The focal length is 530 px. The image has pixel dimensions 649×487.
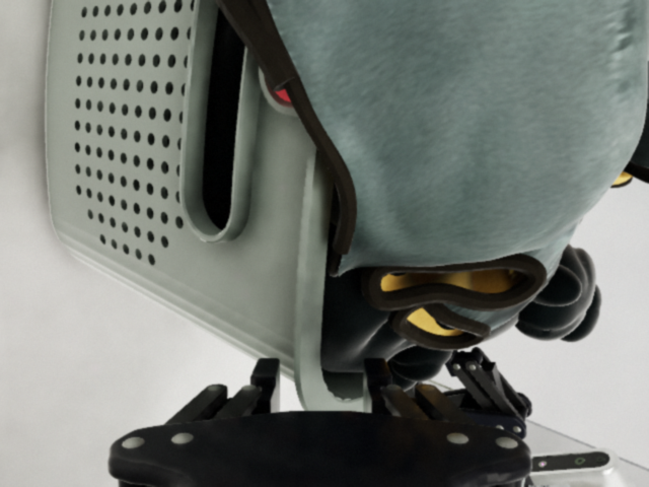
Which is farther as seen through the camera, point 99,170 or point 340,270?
point 99,170

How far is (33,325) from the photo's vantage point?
0.30m

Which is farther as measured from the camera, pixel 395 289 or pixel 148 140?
pixel 148 140

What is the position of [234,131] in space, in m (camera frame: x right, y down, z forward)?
(-0.033, -0.041, 0.197)

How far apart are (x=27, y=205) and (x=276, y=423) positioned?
0.738 feet

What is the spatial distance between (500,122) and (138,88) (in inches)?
5.91

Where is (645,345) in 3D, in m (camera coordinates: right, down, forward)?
(0.407, 0.129, 0.675)

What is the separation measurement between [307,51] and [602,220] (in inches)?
27.90

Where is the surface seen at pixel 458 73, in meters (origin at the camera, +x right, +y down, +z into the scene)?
(0.037, -0.047, 0.148)

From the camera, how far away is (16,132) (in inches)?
10.65

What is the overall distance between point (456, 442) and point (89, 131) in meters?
0.22

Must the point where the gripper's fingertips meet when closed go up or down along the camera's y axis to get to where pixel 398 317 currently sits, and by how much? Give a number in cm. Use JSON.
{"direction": "up", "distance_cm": 2.2}

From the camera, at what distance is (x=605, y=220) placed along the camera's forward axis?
28.77 inches

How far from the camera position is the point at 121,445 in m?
0.11

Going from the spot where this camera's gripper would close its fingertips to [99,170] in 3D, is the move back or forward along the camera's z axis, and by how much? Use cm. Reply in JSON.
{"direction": "forward", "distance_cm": 6.6}

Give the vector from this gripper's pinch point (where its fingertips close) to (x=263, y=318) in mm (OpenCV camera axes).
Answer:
(-21, -22, 8)

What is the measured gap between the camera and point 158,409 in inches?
15.30

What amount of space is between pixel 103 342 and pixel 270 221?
0.21 metres

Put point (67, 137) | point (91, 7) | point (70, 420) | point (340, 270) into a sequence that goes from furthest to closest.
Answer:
1. point (70, 420)
2. point (67, 137)
3. point (91, 7)
4. point (340, 270)

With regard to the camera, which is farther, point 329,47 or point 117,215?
point 117,215

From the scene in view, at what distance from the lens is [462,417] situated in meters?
0.14

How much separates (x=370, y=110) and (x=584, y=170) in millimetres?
64

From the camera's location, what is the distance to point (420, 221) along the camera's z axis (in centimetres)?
15.5

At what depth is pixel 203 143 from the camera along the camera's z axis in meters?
0.20

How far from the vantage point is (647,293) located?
685mm

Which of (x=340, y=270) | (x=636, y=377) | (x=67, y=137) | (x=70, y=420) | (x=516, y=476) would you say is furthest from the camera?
(x=636, y=377)

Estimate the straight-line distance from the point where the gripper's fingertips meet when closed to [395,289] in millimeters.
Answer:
42
